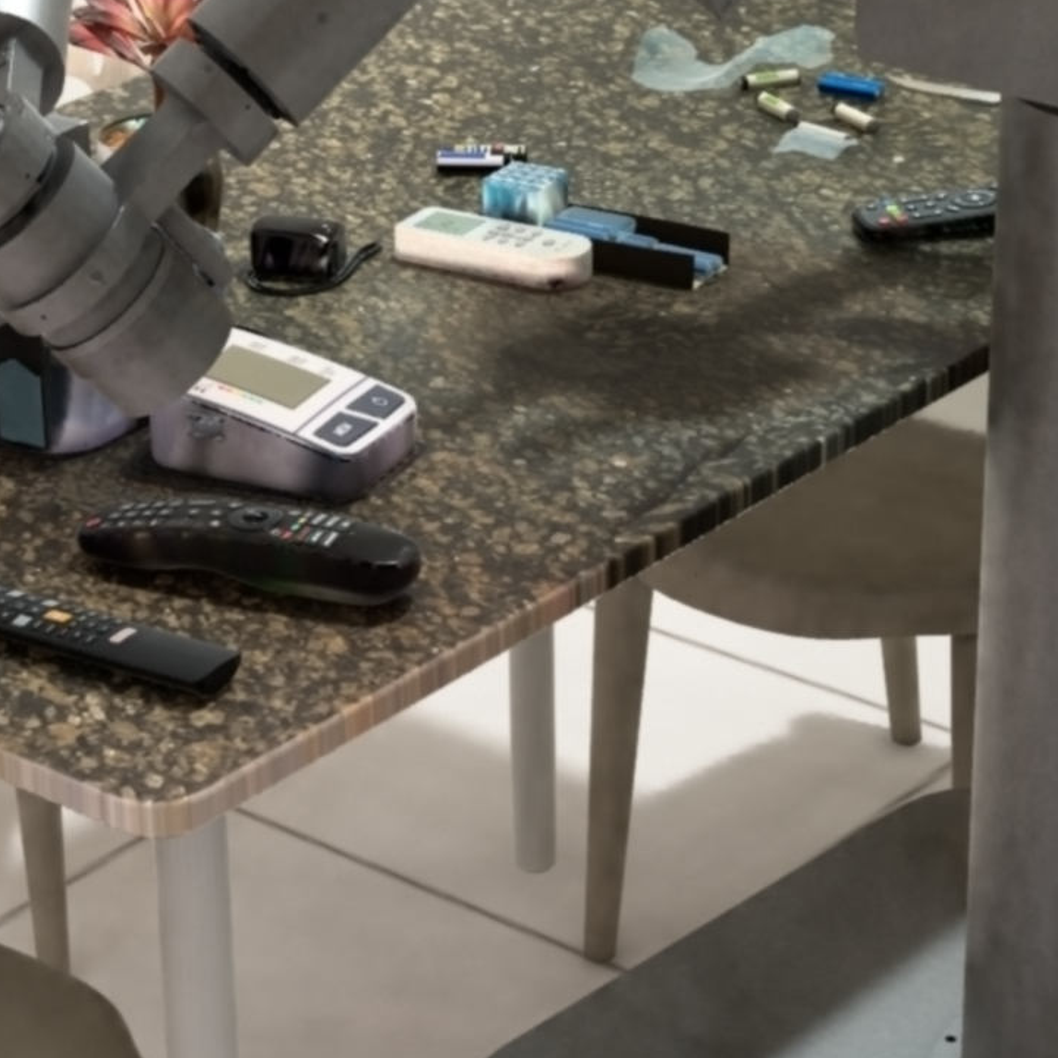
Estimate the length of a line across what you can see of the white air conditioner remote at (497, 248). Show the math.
True size ≈ 12.9 cm
Edges: (395, 228), (591, 268)
Size in the image = √((591 − 395)² + (268 − 228)²) = 200 px
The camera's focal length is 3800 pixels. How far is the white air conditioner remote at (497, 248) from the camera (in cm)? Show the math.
Depth = focal length × true size ÷ size in the image = 3800 × 12.9 ÷ 200 = 245.1 cm
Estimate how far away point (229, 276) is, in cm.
163.3
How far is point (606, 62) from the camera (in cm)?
272.0
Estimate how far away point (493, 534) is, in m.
2.008
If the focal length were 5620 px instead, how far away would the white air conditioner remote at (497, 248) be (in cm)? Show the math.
Depth = focal length × true size ÷ size in the image = 5620 × 12.9 ÷ 200 = 362.5 cm
